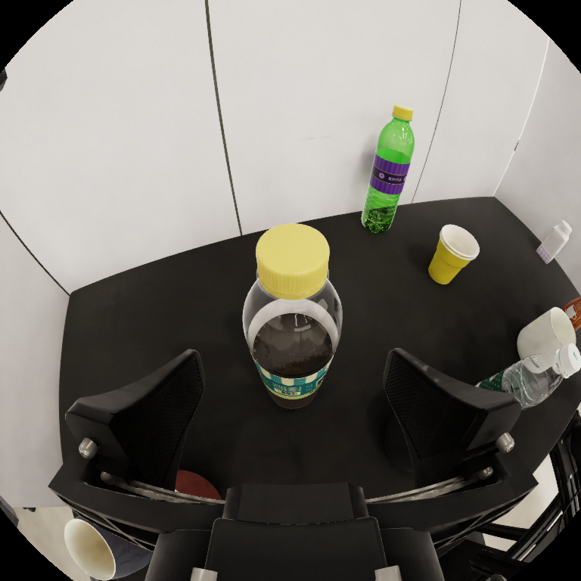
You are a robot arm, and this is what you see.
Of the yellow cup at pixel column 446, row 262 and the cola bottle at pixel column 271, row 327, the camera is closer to the cola bottle.
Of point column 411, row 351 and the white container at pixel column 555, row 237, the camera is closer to point column 411, row 351.
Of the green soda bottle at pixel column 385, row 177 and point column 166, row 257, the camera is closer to the green soda bottle at pixel column 385, row 177.
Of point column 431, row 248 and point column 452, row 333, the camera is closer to point column 452, row 333.
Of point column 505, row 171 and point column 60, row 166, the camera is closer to point column 60, row 166.
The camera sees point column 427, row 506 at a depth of 0.031 m.
